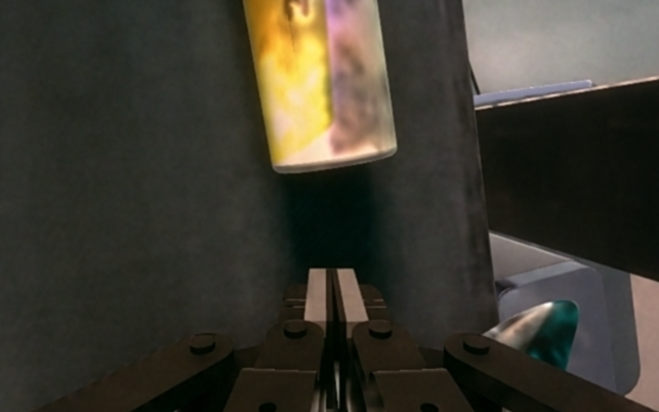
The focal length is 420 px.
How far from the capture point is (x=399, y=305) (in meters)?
0.159

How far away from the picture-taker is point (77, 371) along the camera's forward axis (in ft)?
0.449

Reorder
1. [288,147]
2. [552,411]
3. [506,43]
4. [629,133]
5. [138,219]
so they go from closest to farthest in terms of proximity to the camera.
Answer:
[552,411] → [288,147] → [138,219] → [629,133] → [506,43]

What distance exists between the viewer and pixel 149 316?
14.0cm

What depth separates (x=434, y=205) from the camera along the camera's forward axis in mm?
157

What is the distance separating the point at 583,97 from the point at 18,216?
0.365m

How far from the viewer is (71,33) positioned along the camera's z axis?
12.3 cm

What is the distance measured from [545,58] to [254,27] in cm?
104.4

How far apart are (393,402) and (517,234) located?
435 mm

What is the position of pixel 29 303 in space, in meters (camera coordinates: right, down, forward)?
(-0.093, 0.030, 0.131)

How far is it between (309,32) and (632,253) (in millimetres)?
327

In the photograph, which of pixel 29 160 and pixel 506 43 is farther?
pixel 506 43

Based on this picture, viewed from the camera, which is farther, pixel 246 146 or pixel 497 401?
pixel 246 146

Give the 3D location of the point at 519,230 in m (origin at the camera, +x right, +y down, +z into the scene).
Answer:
(0.197, 0.023, 0.450)

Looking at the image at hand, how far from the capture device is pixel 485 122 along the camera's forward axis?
1.512ft

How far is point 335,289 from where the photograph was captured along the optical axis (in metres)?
0.116

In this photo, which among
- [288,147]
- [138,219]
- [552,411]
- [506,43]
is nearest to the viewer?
[552,411]

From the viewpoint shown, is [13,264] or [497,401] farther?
[13,264]

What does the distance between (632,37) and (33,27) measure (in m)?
1.257

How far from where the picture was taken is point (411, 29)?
14.6 cm

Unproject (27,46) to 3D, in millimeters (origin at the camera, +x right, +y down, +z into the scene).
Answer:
(-90, -48, 121)

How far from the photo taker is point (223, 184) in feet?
0.456

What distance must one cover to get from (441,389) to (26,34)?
14.3cm
